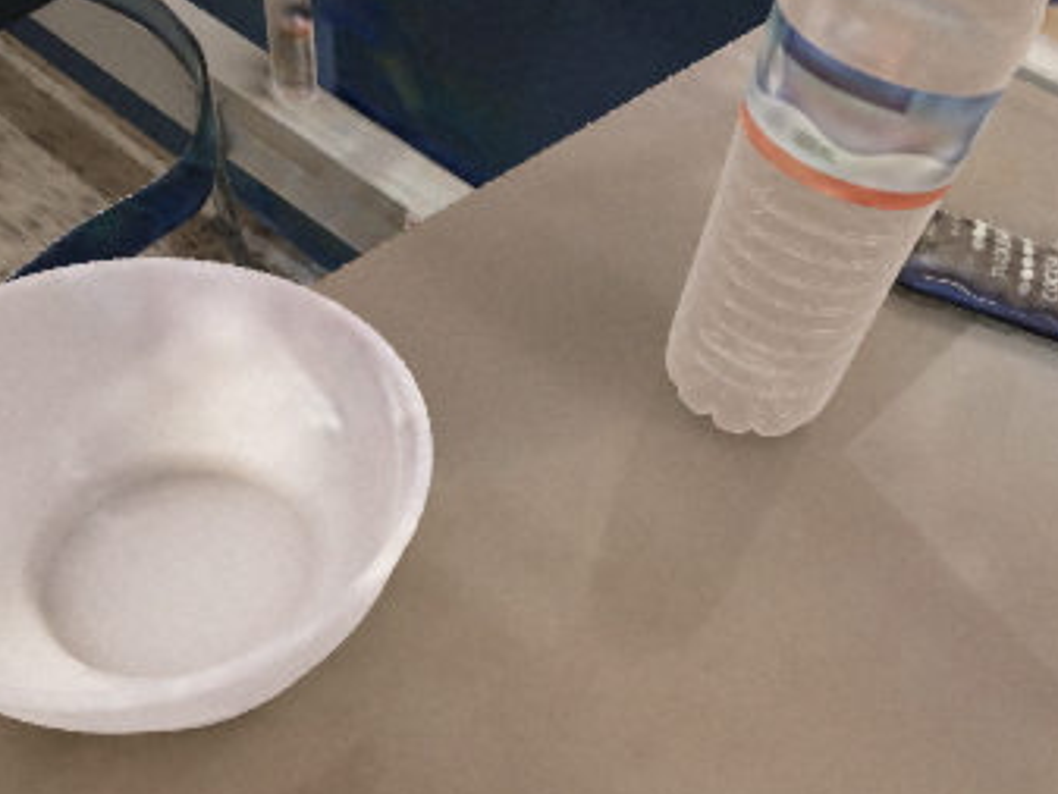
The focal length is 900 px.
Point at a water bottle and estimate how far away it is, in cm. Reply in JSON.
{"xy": [965, 4], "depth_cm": 19.9}
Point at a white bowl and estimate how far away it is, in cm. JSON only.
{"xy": [58, 418], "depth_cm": 24.6}
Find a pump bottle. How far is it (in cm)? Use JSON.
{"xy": [293, 67], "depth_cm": 111.8}
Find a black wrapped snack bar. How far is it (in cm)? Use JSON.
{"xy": [990, 258], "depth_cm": 38.8}
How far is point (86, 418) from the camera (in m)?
0.250
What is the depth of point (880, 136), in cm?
22.3
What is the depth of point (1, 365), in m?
0.231
